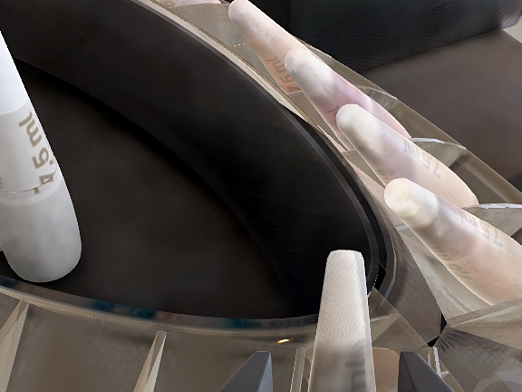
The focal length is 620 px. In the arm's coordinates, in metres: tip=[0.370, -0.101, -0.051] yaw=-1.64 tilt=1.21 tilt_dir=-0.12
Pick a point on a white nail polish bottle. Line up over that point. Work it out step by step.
White nail polish bottle: at (19, 226)
Where the gripper would land: below the picture
Gap right in the picture ≈ -0.086 m
Gap up in the picture ≈ 0.062 m
Picture right, in the arm's axes = (cos(yaw), sin(yaw)) = (cos(-1.64), sin(-1.64)) = (-0.069, -0.998)
Picture up, in the arm's axes = (-sin(yaw), cos(yaw)) = (0.998, -0.069)
Move = gap right × picture right + gap up × picture up = -0.086 × (-0.069, -0.998) + 0.062 × (0.998, -0.069) = (0.068, 0.082) m
Goal = tip + move = (0.370, -0.101) + (0.068, 0.082) = (0.438, -0.019) m
Length of the move = √(0.068² + 0.082²) = 0.107 m
Already lined up (within 0.02 m)? 0.107 ≥ 0.02, so no
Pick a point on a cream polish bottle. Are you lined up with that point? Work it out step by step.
Cream polish bottle: at (490, 279)
Where the gripper would land: below the picture
Gap right in the picture ≈ 0.055 m
Gap up in the picture ≈ 0.059 m
Picture right, in the arm's axes = (cos(yaw), sin(yaw)) = (cos(-1.64), sin(-1.64)) = (-0.069, -0.998)
Picture up, in the arm's axes = (-sin(yaw), cos(yaw)) = (0.998, -0.069)
Move = gap right × picture right + gap up × picture up = 0.055 × (-0.069, -0.998) + 0.059 × (0.998, -0.069) = (0.055, -0.059) m
Goal = tip + move = (0.370, -0.101) + (0.055, -0.059) = (0.425, -0.160) m
Length of the move = √(0.055² + (-0.059)²) = 0.081 m
Lined up (within 0.02 m)? 0.081 ≥ 0.02, so no
